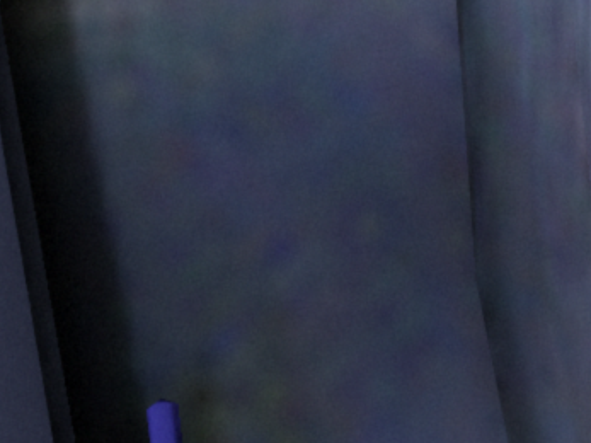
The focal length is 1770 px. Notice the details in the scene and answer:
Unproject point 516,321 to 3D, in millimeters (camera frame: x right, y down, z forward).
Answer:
(16, 7, 124)

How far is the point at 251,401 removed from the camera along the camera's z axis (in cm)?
12.2

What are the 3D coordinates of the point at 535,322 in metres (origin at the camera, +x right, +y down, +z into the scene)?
(0.017, 0.007, 0.125)

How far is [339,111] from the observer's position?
0.126 meters

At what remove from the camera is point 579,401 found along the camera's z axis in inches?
4.92

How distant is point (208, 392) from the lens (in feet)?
0.401

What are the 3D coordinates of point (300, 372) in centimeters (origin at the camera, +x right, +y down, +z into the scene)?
(0.0, 1.0, 12.2)

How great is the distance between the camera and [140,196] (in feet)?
0.415

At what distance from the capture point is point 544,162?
13.0cm

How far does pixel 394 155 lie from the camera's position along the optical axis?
0.124 metres

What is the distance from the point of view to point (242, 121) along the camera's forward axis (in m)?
0.127

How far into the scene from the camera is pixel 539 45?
132 millimetres
